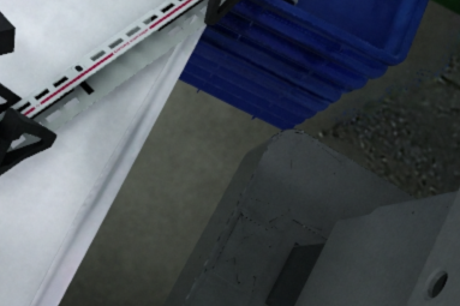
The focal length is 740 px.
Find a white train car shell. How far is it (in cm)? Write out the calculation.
Pixel: (103, 79)
Edges: (112, 37), (136, 72)
Apparent span = sqrt((136 - 112)**2 + (72 - 37)**2) = 42 px
Actual span ~ 4.4 cm
Depth = focal length * actual span / apparent span = 740 * 4.4 / 42 = 77.5 cm
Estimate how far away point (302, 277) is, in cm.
118.3
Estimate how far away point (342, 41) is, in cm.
106.8
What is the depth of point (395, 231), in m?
0.900
